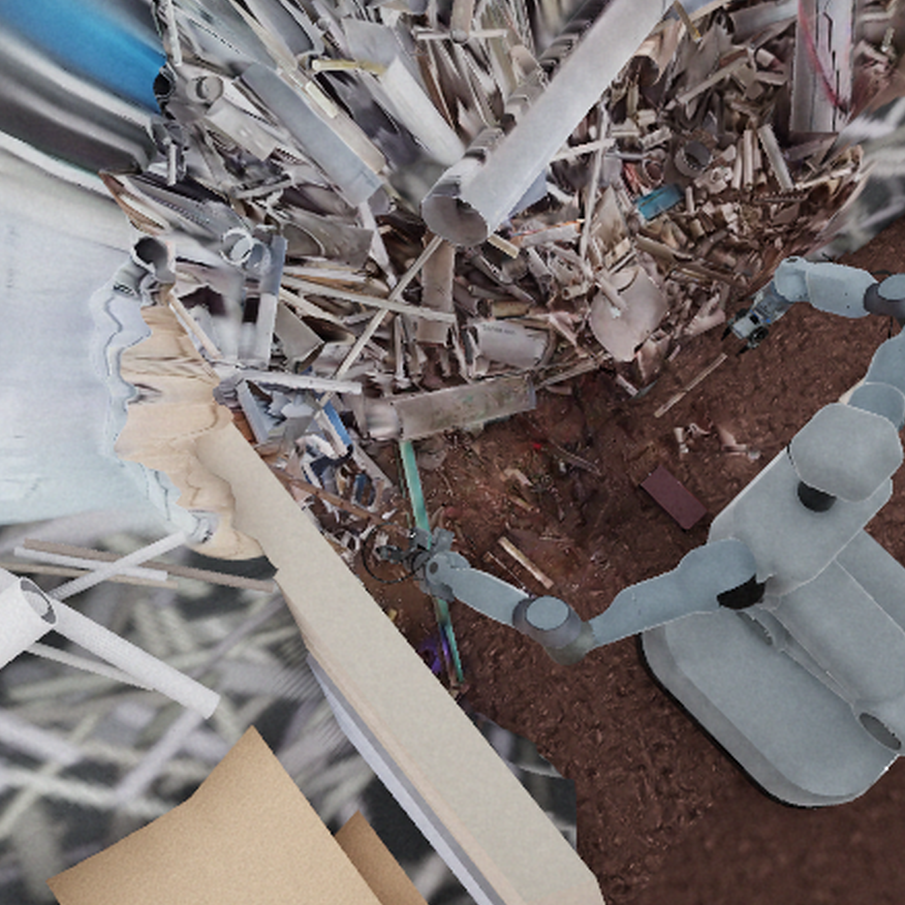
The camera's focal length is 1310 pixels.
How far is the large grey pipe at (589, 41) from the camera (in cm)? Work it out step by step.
True span ≈ 17.1 cm
Edges: (568, 24), (621, 67)
Span in the image = √((621 - 568)² + (67 - 24)²) = 68 px
Distance from the camera = focal length × true span / span in the image = 1310 × 17.1 / 68 = 329.4 cm
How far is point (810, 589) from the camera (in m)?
2.753
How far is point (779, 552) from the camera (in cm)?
246.8
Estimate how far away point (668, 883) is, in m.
2.985
